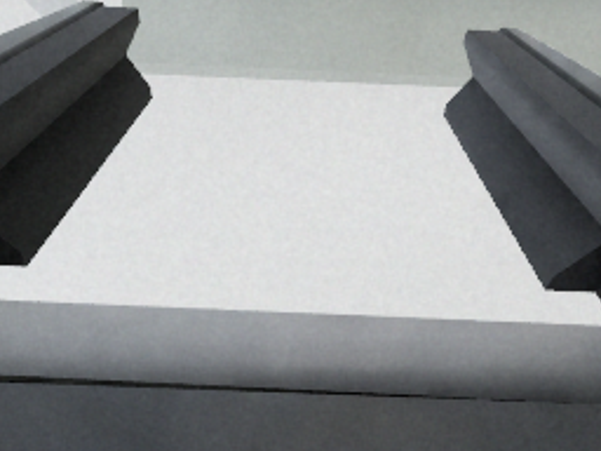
Query: What's the distance to the point at [503, 71] from the camera position, in millimeters? Reply in plain English.
Result: The camera is 68 mm from the point at [503, 71].
Query: Please tell me the depth of the point at [456, 355] as seen from the camera. [millimeters] Reply in plain English.
Result: Around 27 mm.
Query: Could you estimate how far the point at [111, 102] is from the camera, in millimeters? Reply in plain English.
Result: It's roughly 80 mm from the lens.
Query: Find the depth of the point at [191, 12]. [millimeters] Reply in plain English.
Result: About 631 mm.
